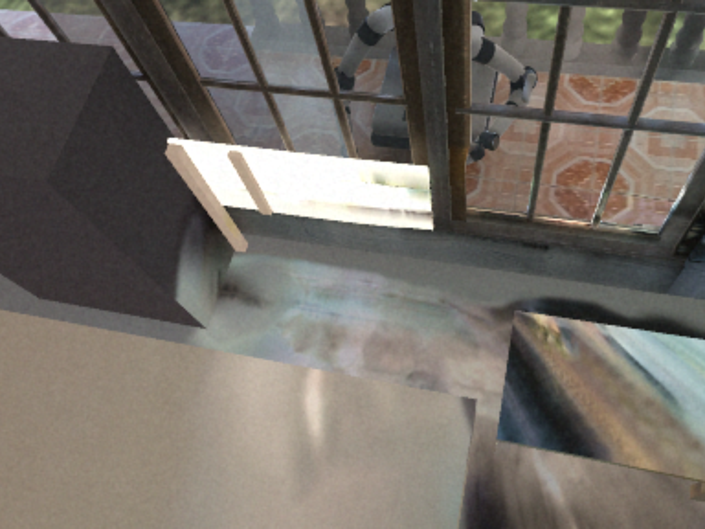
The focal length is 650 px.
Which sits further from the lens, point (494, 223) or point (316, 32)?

Point (494, 223).

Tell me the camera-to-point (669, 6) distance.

1.31 meters.

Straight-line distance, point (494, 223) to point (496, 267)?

0.27 meters.

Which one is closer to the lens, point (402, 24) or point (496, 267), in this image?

Point (402, 24).

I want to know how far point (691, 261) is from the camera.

2.12 meters.

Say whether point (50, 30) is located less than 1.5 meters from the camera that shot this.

No.

